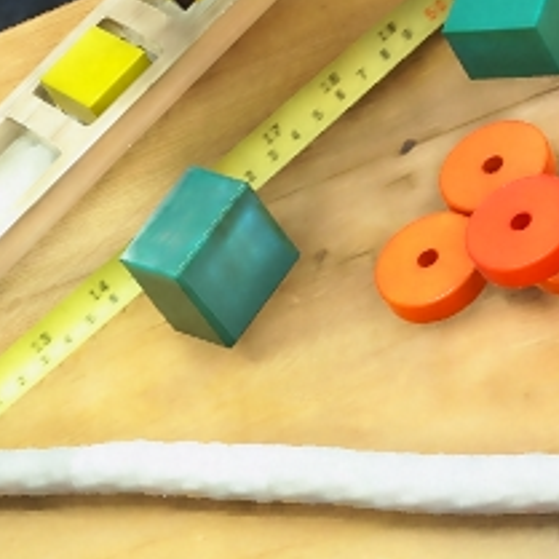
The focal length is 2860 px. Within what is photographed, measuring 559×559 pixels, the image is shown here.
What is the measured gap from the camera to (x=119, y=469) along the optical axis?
86.3 cm

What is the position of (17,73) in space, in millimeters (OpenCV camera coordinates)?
(-95, -75, 1036)

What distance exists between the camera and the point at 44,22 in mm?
1048

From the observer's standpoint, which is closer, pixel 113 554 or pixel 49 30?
pixel 113 554

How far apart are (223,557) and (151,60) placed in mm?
226

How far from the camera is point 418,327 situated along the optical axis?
0.86 meters

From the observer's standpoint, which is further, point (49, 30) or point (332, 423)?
point (49, 30)

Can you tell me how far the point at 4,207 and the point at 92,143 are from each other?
0.04 m

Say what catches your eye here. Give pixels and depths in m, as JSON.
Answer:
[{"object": "orange ring", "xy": [410, 276], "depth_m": 0.866}]

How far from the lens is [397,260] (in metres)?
0.87

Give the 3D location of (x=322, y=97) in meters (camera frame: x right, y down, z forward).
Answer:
(0.014, -0.060, 0.937)

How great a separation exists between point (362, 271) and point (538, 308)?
0.07 metres

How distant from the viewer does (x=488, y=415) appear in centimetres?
83.1

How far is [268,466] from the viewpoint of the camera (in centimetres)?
83.5

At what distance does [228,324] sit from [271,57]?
0.12 m

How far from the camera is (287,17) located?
0.99 meters

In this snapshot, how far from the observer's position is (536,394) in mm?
828
